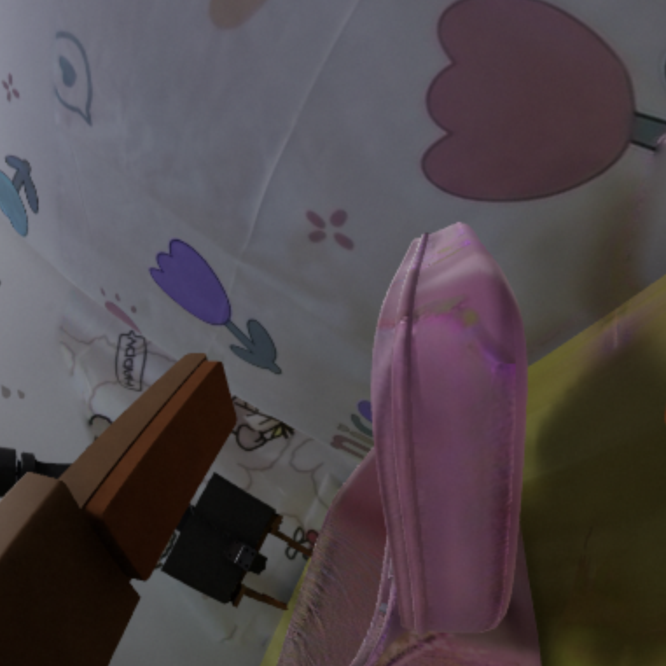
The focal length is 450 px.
Input: In this picture, how far from the camera is the surface at x=214, y=575?
Output: Approximately 47.4 centimeters.
Input: The surface at x=516, y=394 nearer to the lens than the surface at x=42, y=541? Write 1 for yes and 0 for no.
Output: 0
Input: Looking at this photo, what's the depth of the surface at x=406, y=490?
Output: Approximately 9.0 centimeters.
Input: Between the surface at x=520, y=373 and the surface at x=516, y=394, what's the distance?
Output: Approximately 0.4 centimeters.
Input: Give the depth of the surface at x=520, y=373 relative to the camera.
Output: Approximately 8.3 centimeters.
Input: the surface at x=429, y=549 further than 4.1 centimeters from cam
Write 1 for yes and 0 for no.
Output: 1
